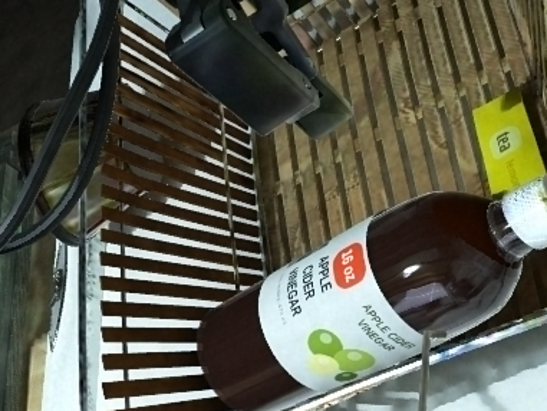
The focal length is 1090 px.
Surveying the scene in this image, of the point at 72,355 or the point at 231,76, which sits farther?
the point at 72,355

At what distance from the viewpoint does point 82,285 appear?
521 mm

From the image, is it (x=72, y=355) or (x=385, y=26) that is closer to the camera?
(x=385, y=26)

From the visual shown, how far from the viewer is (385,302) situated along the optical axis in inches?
17.51

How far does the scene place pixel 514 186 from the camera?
0.505 metres

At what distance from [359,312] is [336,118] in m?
0.083

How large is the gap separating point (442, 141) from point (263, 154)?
0.389ft

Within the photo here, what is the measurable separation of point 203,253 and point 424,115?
0.447 feet

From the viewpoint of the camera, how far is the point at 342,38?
24.88 inches

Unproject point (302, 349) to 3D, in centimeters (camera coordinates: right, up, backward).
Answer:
(1.3, -6.3, -47.5)

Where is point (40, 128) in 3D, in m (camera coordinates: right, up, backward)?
(-0.134, 0.044, -0.635)

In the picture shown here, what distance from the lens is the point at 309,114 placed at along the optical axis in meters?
0.461

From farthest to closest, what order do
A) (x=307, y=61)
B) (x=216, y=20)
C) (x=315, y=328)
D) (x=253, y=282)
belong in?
(x=253, y=282), (x=315, y=328), (x=307, y=61), (x=216, y=20)

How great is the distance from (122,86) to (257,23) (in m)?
0.195

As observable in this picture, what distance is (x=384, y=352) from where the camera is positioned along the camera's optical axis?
1.512 ft

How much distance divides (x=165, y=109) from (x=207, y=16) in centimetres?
23.6

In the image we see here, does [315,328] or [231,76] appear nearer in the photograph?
[231,76]

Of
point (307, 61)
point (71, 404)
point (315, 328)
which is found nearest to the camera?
point (307, 61)

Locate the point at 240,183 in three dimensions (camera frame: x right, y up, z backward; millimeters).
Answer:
(-19, 13, -619)

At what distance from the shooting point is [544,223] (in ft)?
1.362

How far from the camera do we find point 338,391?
0.402 m

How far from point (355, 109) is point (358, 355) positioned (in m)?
0.179

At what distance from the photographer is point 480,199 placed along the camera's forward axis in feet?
1.454
